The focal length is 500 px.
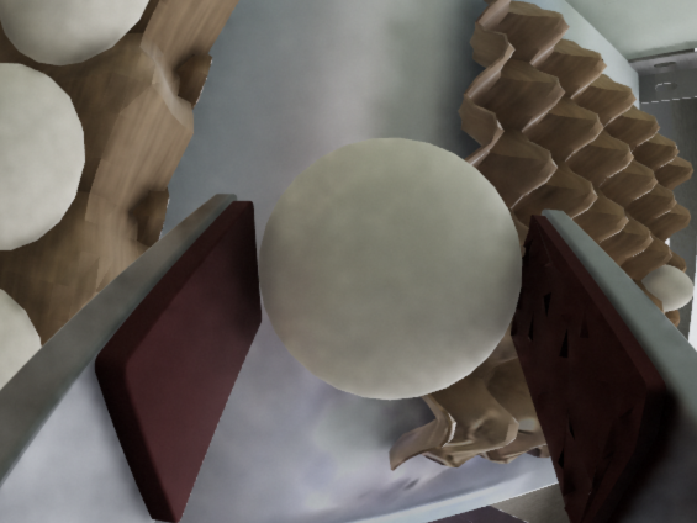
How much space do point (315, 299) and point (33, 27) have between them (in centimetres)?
9.6

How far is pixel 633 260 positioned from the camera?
37.8cm

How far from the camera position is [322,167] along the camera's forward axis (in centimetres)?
7.0

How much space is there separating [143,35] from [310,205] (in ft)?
0.337

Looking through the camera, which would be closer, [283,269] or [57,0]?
[283,269]

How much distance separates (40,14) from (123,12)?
20 mm

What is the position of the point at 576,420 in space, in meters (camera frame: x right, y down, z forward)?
(0.024, 0.017, 0.048)

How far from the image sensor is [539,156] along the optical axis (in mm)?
257

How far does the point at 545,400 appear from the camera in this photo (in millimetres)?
58

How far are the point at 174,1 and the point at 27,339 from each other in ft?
0.324

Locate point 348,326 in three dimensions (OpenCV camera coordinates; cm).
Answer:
(0.0, 0.8, 6.1)

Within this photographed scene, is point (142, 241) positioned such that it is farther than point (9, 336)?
Yes

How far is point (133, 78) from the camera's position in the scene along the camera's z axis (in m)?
0.106

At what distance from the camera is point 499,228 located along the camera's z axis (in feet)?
0.212

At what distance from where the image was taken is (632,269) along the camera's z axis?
0.381 meters

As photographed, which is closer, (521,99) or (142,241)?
(142,241)

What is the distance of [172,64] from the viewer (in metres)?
0.151
